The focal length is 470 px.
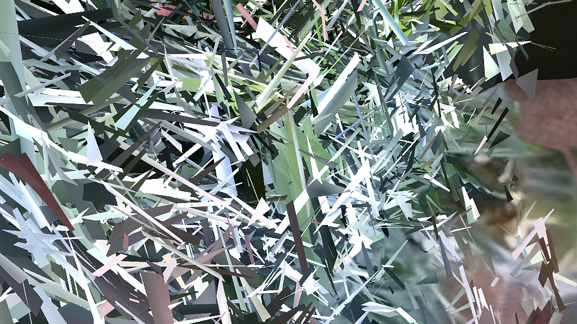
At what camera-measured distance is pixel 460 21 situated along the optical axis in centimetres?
67.5

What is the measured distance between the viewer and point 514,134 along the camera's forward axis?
2.366 ft

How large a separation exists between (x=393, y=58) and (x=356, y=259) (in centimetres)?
30.9

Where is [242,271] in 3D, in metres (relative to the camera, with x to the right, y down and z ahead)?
(-0.035, 0.083, 0.361)

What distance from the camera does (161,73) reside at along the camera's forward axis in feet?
1.466

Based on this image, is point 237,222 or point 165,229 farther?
point 237,222

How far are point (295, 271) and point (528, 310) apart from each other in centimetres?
31.9

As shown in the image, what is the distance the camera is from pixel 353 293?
54.8 cm

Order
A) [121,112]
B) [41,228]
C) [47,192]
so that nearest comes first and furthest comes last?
[47,192] < [41,228] < [121,112]

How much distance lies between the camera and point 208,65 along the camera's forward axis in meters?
0.465

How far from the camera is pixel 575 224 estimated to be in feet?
2.137

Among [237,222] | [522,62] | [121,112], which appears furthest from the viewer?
[522,62]

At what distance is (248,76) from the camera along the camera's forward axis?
0.465 meters

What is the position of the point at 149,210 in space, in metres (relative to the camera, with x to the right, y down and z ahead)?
(-0.086, 0.030, 0.295)

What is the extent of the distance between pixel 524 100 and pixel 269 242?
50.1cm

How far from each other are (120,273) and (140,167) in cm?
9.1

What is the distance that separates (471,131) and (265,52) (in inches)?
13.80

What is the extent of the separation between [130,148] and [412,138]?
0.440 meters

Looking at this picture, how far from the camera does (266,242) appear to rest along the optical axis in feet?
1.514

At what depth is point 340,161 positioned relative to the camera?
519 mm

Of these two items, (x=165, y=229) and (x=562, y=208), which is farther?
(x=562, y=208)

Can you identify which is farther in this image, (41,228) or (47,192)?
(41,228)

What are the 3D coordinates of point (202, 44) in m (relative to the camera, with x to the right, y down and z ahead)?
(-0.095, -0.131, 0.525)
